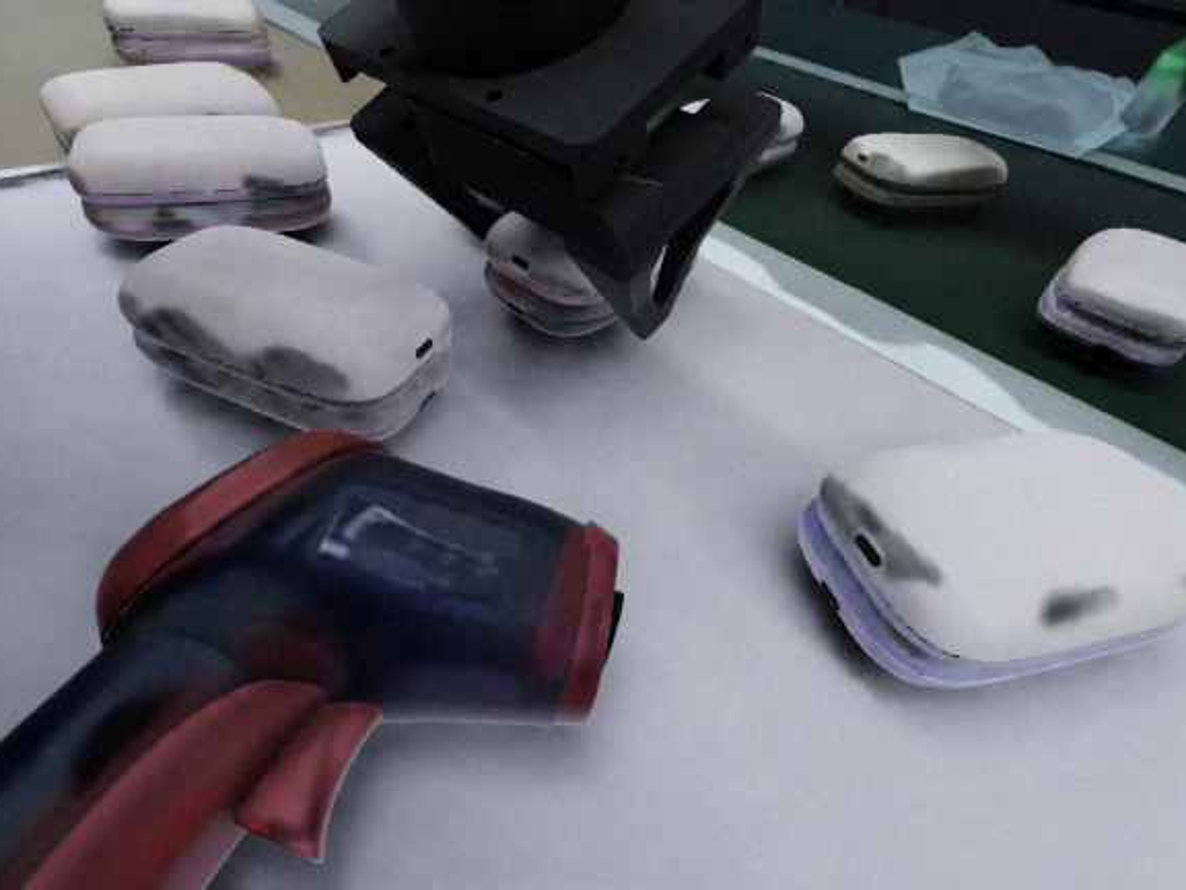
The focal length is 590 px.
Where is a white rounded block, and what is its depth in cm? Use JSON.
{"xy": [305, 353], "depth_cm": 15.4}
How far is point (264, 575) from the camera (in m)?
0.10
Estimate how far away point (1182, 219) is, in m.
0.42
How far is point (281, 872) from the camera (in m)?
0.11
